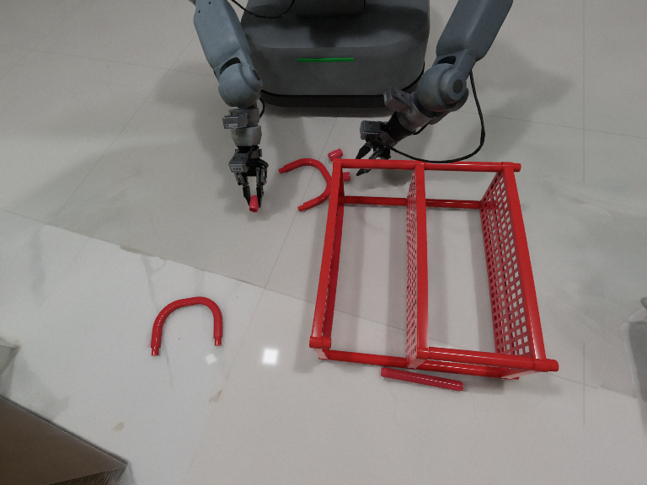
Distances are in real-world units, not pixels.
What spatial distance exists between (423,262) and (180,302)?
605 mm

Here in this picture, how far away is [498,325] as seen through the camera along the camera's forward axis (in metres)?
0.730

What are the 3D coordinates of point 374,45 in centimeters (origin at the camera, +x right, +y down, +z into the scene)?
(13.8, -53.1, 89.7)

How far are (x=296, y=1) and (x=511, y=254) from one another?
34.13 inches

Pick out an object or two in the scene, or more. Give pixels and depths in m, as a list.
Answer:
- red plastic rack [318,340]: 0.614 m
- red curved handle [211,305]: 0.837 m
- red tube [403,376]: 0.717 m

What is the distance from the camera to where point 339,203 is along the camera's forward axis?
37.36 inches

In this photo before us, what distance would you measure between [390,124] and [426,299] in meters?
0.429

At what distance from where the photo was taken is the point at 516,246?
0.664 m

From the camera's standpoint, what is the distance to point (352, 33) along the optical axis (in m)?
0.904

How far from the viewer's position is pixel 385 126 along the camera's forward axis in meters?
0.817

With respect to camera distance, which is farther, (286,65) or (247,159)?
(286,65)

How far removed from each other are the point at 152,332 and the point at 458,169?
0.833 m

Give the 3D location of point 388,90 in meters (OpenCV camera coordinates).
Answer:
(0.143, -0.334, 0.729)

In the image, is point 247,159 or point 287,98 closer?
point 247,159

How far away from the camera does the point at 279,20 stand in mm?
957

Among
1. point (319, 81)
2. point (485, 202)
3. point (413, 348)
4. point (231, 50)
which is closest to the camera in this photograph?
point (413, 348)

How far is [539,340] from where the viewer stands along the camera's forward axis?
0.578m

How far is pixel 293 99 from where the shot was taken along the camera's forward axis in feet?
3.504
